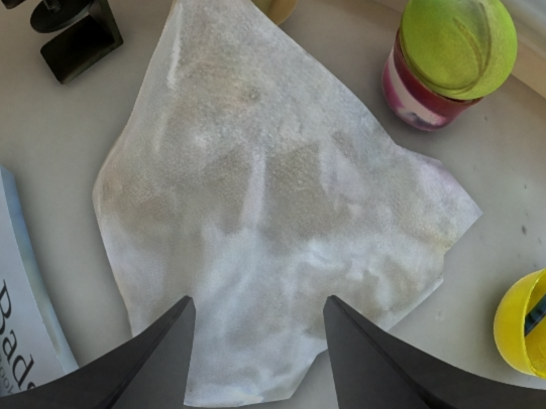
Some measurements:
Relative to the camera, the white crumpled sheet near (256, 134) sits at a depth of 13.4 centimetres.
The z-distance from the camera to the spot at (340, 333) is 9.7 centimetres.
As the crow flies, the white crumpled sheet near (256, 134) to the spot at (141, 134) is 5.1 centimetres.
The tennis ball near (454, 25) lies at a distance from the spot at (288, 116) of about 8.3 centimetres.
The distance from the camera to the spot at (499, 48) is 11.1 centimetres.
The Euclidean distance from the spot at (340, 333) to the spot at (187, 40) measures 12.3 centimetres.
